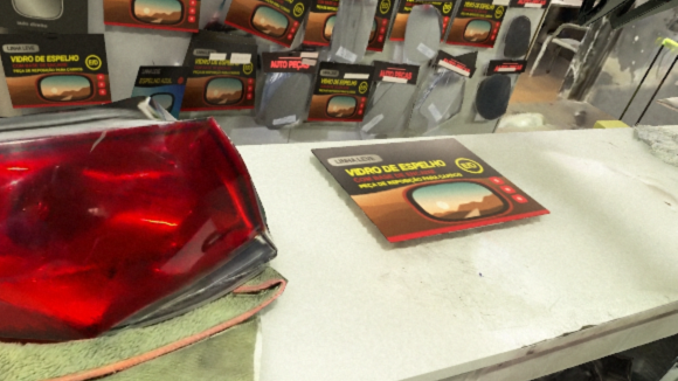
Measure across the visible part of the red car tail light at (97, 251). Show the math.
True span ≈ 16.5 cm
Opposite edges: (74, 107), (111, 334)
Span in the image = sqrt((111 - 74)^2 + (334 - 107)^2) = 230 px
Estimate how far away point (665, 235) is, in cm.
64.9
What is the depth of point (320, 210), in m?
0.561
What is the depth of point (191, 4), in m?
1.311
